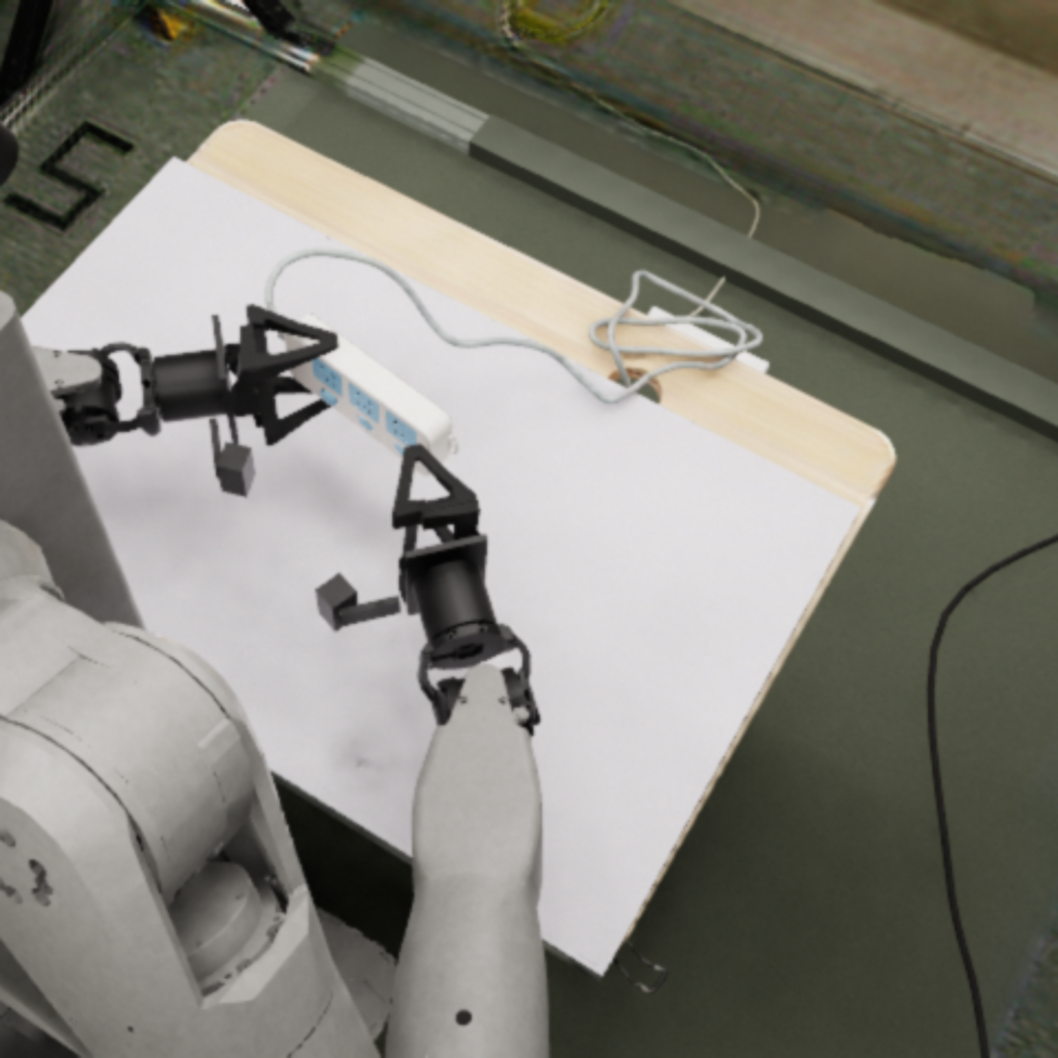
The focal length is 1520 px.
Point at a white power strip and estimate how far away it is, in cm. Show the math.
Location: (386, 400)
Edge pixels: (317, 357), (449, 454)
Size in pixels = √((449 - 317)² + (454 - 357)²) = 164 px
Real size ≈ 13.8 cm
Distance = focal length · real size / size in pixels = 1520 · 13.8 / 164 = 127.9 cm
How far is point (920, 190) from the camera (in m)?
2.492
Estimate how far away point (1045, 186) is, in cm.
250.3
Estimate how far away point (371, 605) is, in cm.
119.7
